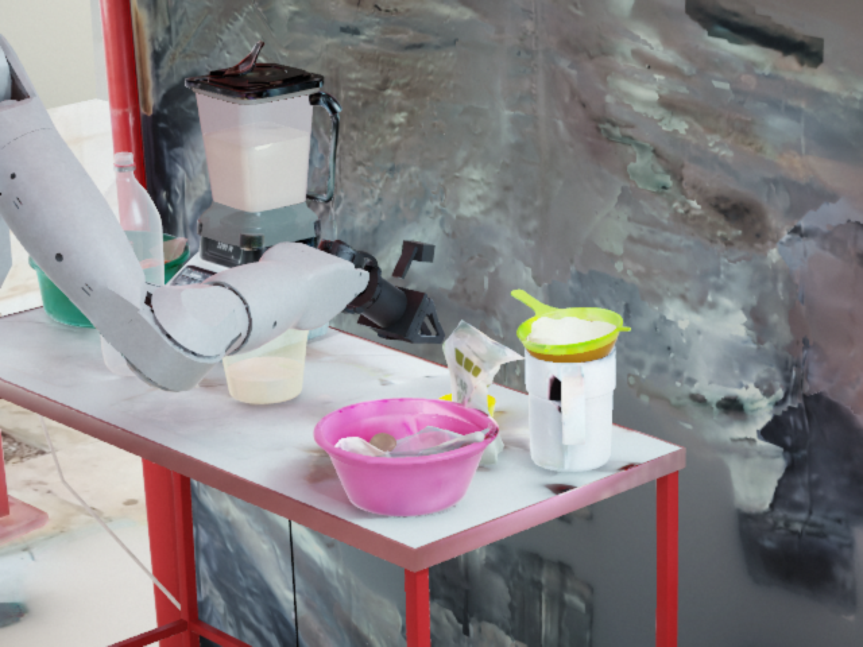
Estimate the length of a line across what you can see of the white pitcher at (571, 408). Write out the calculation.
True size ~ 11.3 cm
Edge pixels: (528, 410), (612, 408)
Size in the image = sqrt((612 - 528)**2 + (410 - 408)**2) = 84 px
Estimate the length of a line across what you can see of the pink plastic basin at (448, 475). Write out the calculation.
True size ~ 19.5 cm
Edge pixels: (330, 456), (481, 456)
Size in the image = 481 - 330 = 151 px
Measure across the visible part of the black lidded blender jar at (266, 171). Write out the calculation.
True size ~ 22.9 cm
Edge pixels: (266, 98), (266, 246)
Size in the image = 246 - 98 = 148 px
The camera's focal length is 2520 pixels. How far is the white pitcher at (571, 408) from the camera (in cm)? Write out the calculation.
Distance from the camera = focal length * true size / size in the image = 2520 * 11.3 / 84 = 339.0 cm
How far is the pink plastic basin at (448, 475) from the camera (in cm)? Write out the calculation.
Distance from the camera = focal length * true size / size in the image = 2520 * 19.5 / 151 = 325.4 cm
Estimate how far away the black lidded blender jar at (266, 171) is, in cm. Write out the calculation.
Distance from the camera = focal length * true size / size in the image = 2520 * 22.9 / 148 = 389.9 cm
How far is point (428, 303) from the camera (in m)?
3.451
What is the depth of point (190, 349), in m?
2.937
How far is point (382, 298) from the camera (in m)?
3.403
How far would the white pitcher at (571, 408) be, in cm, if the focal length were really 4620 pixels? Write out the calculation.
Distance from the camera = focal length * true size / size in the image = 4620 * 11.3 / 84 = 621.5 cm
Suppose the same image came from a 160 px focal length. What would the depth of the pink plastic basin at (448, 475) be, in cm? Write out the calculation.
Distance from the camera = focal length * true size / size in the image = 160 * 19.5 / 151 = 20.7 cm
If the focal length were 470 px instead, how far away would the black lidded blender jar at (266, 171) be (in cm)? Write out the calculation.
Distance from the camera = focal length * true size / size in the image = 470 * 22.9 / 148 = 72.7 cm
